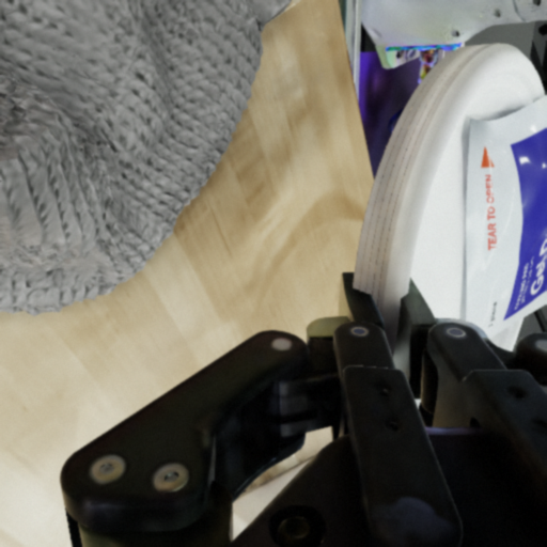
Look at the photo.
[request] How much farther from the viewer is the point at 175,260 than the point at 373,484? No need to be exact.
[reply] The point at 175,260 is 0.22 m farther back.
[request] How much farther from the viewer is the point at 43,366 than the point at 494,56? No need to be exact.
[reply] The point at 43,366 is 0.08 m farther back.
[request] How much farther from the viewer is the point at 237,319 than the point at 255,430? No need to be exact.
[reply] The point at 237,319 is 0.23 m farther back.
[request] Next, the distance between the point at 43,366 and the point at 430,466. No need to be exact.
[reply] Roughly 0.22 m in a straight line.
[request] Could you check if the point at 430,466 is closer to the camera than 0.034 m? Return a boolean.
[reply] False
